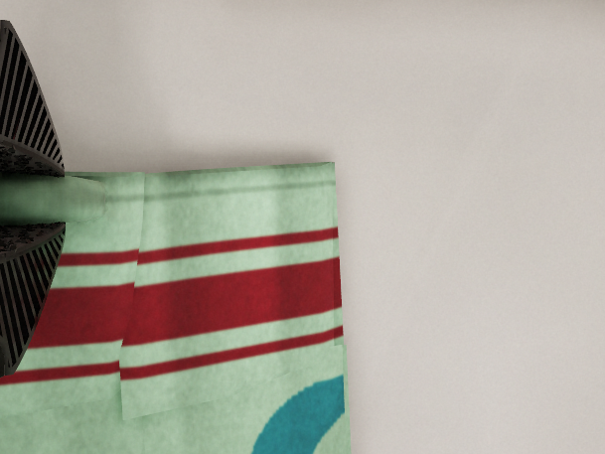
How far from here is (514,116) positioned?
0.310 meters

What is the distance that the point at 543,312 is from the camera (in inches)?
13.00

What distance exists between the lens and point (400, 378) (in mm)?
304

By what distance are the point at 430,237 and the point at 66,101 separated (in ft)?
0.482

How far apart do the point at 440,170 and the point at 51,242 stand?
0.541 ft

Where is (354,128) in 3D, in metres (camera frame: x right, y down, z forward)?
(0.019, -0.037, 0.281)

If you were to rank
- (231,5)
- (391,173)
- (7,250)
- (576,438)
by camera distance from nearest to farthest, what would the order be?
1. (7,250)
2. (231,5)
3. (391,173)
4. (576,438)

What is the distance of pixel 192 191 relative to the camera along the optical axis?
244mm

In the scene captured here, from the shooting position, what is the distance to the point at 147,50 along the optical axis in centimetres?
24.7

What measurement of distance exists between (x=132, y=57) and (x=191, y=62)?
0.019m

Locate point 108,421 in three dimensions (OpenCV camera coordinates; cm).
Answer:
(-6.3, 6.3, 24.7)

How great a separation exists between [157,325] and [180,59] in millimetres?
88

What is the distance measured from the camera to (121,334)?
0.241 metres

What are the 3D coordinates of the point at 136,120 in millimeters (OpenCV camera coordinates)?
(-54, -35, 249)

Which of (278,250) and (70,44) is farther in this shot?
(278,250)

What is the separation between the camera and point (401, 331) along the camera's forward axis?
11.86 inches

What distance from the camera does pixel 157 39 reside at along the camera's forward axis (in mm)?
248

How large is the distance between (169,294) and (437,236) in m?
0.114

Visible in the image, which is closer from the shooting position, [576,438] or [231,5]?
[231,5]

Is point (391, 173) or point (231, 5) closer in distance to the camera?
point (231, 5)

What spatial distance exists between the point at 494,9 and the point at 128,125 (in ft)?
0.502

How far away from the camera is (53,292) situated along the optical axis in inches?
8.85

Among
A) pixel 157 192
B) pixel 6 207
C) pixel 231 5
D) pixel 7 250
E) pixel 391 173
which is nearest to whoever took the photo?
pixel 7 250
